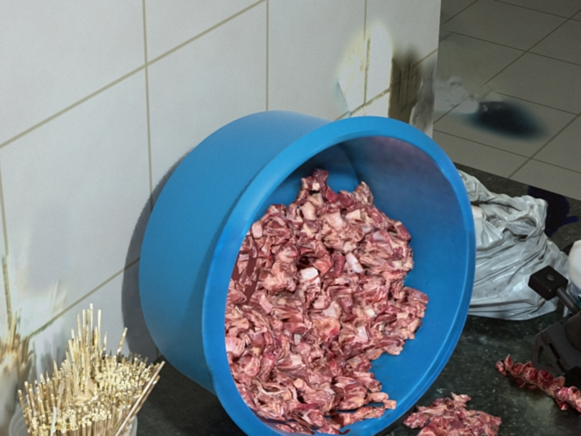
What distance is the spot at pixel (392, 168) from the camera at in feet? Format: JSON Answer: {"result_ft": 7.7}
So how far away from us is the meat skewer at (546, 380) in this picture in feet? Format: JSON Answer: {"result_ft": 7.7}
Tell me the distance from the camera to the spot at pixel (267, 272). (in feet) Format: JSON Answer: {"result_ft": 7.7}
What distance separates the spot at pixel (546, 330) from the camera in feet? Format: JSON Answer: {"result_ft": 7.1}
